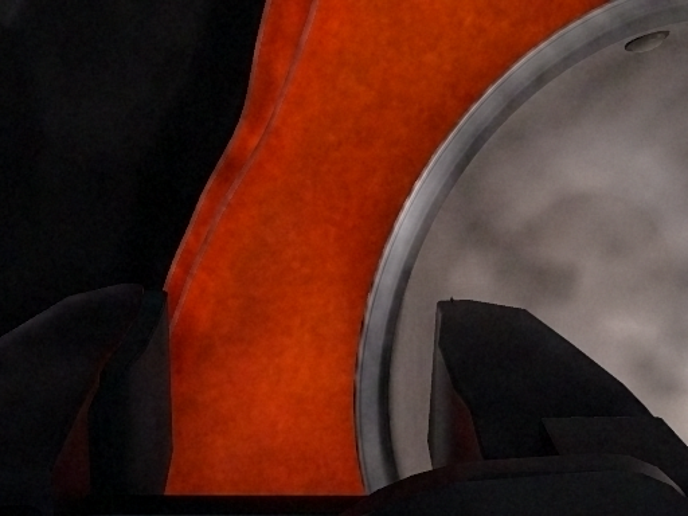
Pixel (237, 75), relative to the gripper: left side or right side?
A. right
B. left
B.
Camera distance of pixel (237, 75)?
A. 25.3 cm
B. 52.7 cm
C. 12.2 cm
D. 5.8 cm
C.
What's the distance between the gripper's fingertips and pixel (362, 3)?
A. 5.1 cm
B. 2.3 cm
A.
From the wrist cam's point of view, where is pixel (30, 101) relative to the gripper's aim, horizontally and vertically?
A. 3.8 cm right; 3.5 cm up
B. 3.8 cm left; 3.5 cm up
C. 3.8 cm right; 3.5 cm down
D. 3.8 cm left; 3.5 cm down
B.
Along the approach direction, how far is pixel (30, 101) past the fingertips in centimeters?
1.3 cm
